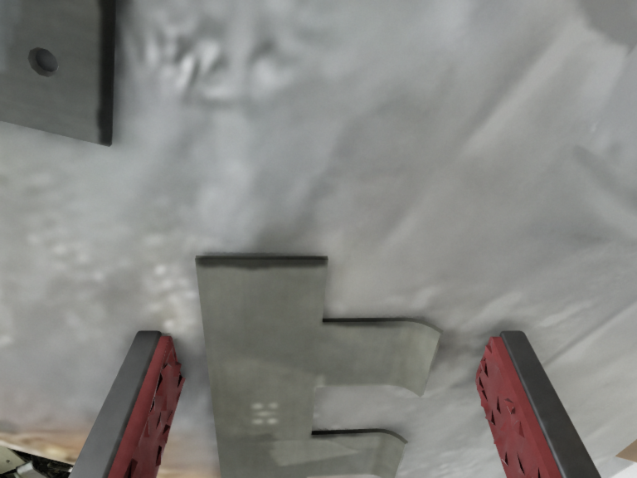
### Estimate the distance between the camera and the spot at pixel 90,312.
94 mm

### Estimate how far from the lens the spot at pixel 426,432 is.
127 mm

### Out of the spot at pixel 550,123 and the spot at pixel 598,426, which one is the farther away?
The spot at pixel 598,426

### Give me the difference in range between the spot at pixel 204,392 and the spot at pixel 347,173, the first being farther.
30 mm

